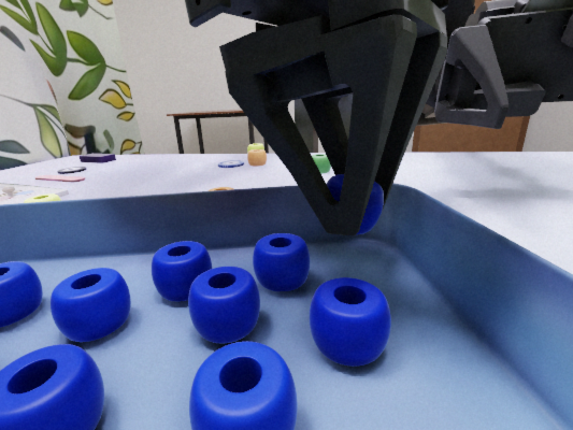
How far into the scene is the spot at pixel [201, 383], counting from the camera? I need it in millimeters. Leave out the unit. 75
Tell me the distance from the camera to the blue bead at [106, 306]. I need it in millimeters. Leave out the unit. 115
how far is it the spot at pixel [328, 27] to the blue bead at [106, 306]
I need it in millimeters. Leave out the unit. 127
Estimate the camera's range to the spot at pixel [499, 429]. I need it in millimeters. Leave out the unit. 86
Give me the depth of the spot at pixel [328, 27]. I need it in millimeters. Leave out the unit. 95
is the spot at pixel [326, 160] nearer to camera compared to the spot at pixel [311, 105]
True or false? False
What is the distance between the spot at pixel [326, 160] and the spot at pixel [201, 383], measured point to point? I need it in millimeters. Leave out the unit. 324
